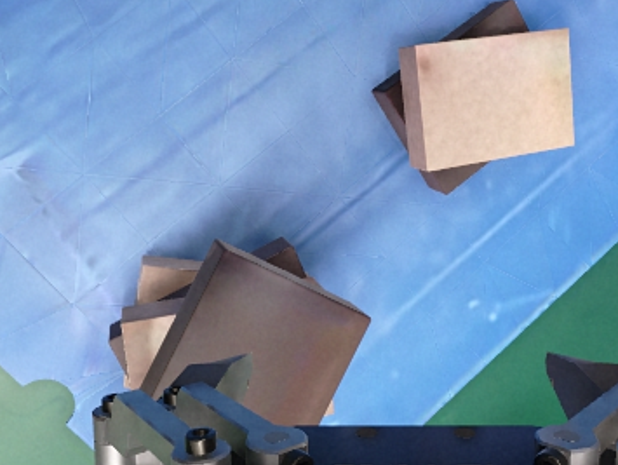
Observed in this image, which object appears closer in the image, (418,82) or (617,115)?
(418,82)

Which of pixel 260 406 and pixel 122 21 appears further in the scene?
pixel 122 21

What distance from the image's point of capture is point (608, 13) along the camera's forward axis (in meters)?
0.413

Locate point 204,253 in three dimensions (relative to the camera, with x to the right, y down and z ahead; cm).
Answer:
(-5.9, 1.2, 37.7)

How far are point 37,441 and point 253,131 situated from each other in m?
0.208

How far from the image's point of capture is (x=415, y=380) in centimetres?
43.0

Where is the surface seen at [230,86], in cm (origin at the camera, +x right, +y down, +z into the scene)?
(-4.3, -8.1, 36.1)

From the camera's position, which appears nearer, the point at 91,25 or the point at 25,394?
the point at 91,25

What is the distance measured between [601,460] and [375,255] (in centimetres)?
28.7

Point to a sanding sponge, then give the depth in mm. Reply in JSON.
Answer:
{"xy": [502, 74], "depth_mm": 348}

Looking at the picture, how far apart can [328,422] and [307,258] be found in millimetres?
108

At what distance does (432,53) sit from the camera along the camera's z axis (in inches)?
13.19

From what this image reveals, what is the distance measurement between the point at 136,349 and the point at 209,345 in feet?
0.136

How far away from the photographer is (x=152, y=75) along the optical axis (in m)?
0.350

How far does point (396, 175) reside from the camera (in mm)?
397

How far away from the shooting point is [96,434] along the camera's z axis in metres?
0.151

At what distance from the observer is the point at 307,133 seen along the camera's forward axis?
0.378 m

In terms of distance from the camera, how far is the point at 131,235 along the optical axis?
36.4 cm
